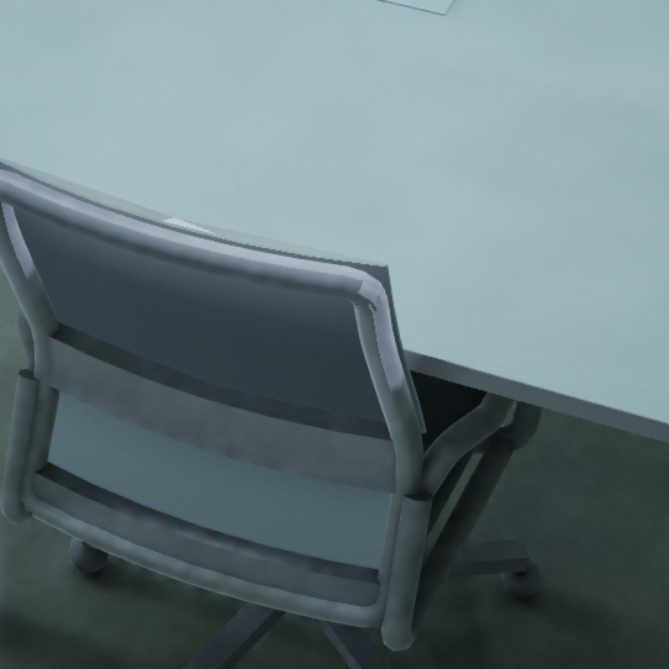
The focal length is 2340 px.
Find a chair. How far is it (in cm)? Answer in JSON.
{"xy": [310, 425], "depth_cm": 242.6}
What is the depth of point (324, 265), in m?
2.168
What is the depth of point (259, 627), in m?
2.904
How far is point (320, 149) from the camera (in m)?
2.559
